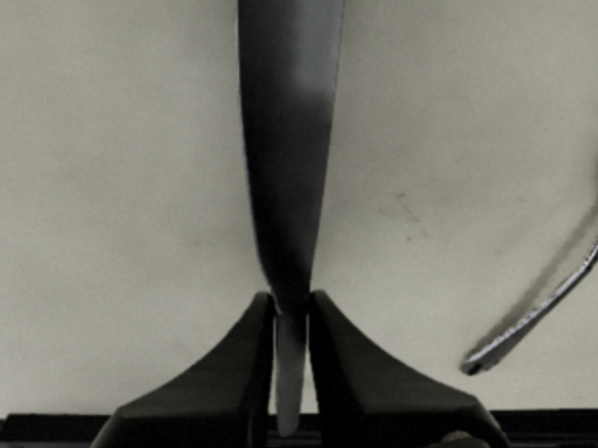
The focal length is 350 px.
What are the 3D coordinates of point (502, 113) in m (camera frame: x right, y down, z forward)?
(0.058, -0.032, 0.100)

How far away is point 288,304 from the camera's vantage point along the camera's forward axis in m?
0.093

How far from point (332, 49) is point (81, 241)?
0.375ft

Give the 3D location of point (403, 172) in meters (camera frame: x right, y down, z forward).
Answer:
(0.033, -0.017, 0.111)

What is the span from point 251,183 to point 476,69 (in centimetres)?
7.1

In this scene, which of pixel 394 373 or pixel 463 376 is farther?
pixel 463 376

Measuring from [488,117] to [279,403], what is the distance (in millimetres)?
124

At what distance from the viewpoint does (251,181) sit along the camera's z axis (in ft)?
0.204

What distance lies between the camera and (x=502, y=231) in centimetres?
13.0

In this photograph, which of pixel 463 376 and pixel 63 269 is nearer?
pixel 63 269

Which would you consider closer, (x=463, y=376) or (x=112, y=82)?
(x=112, y=82)

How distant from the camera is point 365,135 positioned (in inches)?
4.04

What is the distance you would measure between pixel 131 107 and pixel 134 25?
2.1cm

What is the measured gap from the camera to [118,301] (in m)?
0.146

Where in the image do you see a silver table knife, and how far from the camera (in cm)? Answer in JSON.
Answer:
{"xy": [290, 142], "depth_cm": 6.1}

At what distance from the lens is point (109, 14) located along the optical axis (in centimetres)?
8.0

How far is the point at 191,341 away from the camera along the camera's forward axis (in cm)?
16.8

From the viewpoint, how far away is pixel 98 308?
0.149 m
